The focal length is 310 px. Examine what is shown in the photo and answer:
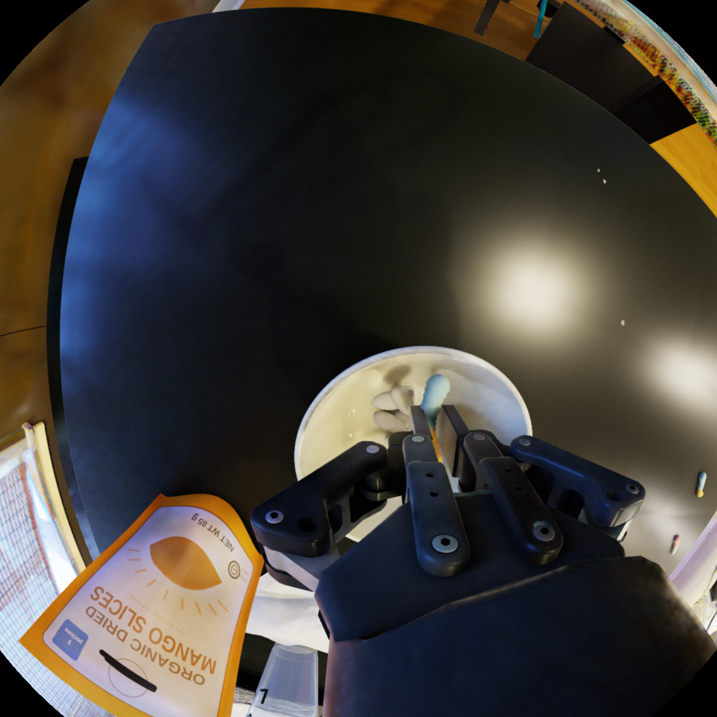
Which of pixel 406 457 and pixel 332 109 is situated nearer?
pixel 406 457

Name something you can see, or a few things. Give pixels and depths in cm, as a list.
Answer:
- dried mango bag (145,605): 12.3 cm
- translucent plastic cup (289,699): 18.5 cm

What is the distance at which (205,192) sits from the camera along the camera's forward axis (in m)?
0.171

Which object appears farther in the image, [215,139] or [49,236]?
[49,236]

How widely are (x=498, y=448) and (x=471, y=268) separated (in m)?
0.111

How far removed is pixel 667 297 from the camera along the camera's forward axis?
174mm

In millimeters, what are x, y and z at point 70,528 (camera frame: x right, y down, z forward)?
(-1111, 641, 712)

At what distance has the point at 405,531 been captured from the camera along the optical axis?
0.243ft

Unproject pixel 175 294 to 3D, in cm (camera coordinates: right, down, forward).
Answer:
(-12.5, -4.5, 18.8)

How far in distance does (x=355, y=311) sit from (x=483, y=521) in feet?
0.459

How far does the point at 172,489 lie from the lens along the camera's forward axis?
22.7 cm

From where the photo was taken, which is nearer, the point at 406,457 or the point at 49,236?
the point at 406,457

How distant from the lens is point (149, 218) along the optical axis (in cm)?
17.5

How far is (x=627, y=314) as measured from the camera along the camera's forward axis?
18.0 centimetres

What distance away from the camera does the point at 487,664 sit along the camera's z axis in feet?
0.069

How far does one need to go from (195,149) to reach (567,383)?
1.027ft

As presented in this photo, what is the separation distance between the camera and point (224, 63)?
0.145 metres

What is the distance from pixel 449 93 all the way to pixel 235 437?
0.932ft
